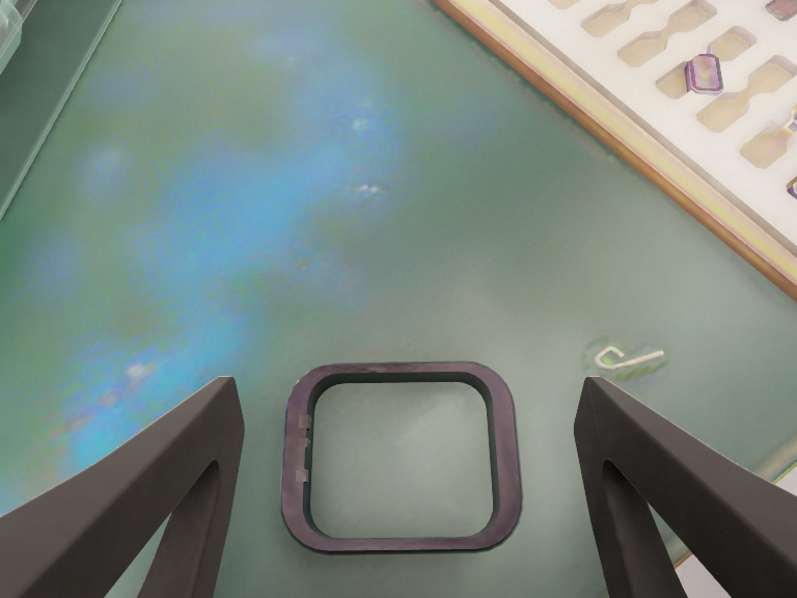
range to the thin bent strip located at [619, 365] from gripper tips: 0.06 metres
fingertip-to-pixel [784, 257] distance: 0.11 metres
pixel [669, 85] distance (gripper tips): 0.12 metres
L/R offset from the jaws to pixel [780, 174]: 0.10 metres right
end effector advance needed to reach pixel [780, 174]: 0.06 metres
